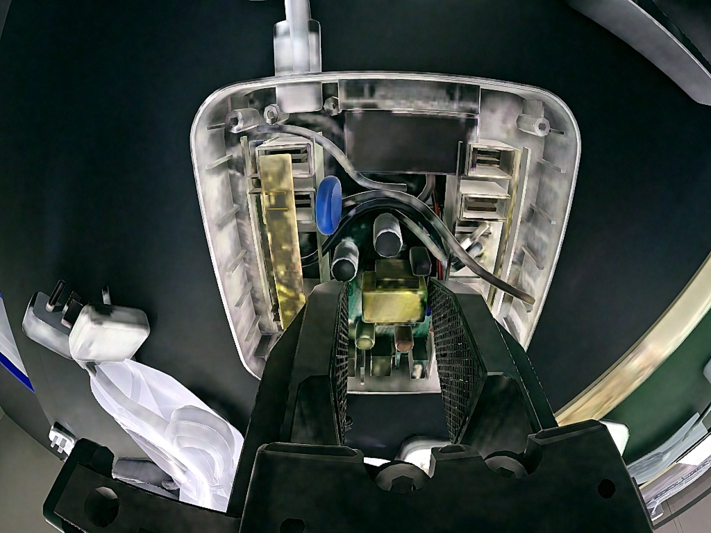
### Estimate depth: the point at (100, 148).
Looks like 96 mm.

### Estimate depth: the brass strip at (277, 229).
Looks like 80 mm.

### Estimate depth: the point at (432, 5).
Looks like 72 mm.

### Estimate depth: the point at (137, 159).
Looks like 99 mm.

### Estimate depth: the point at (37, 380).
Looks like 204 mm.

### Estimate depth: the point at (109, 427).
Looks like 218 mm.

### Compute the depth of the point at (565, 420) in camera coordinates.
Looks like 159 mm.

